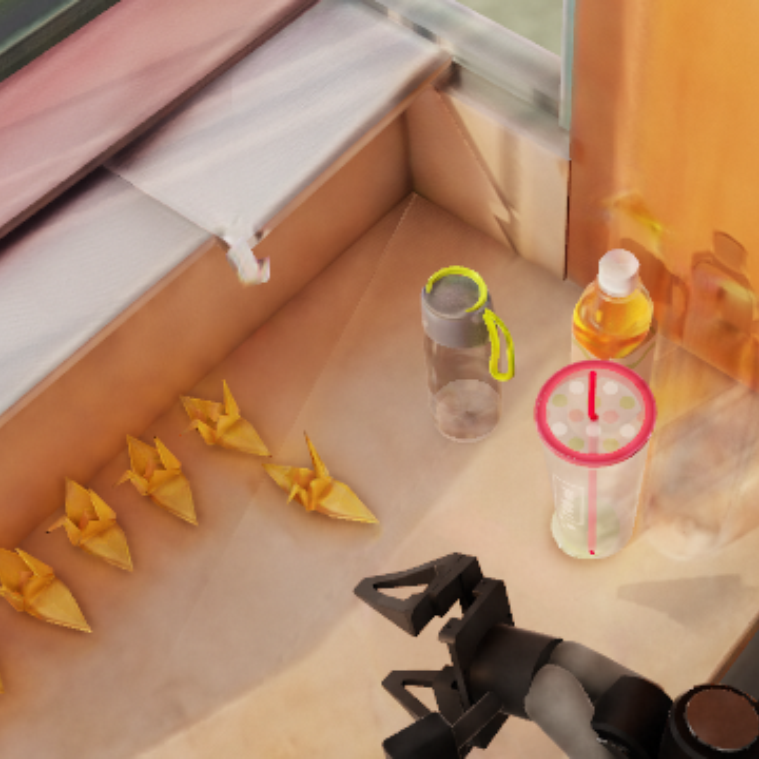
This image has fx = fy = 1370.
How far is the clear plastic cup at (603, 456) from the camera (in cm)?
104.4
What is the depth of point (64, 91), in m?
1.21
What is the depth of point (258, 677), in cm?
109.6
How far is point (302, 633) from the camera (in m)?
1.12
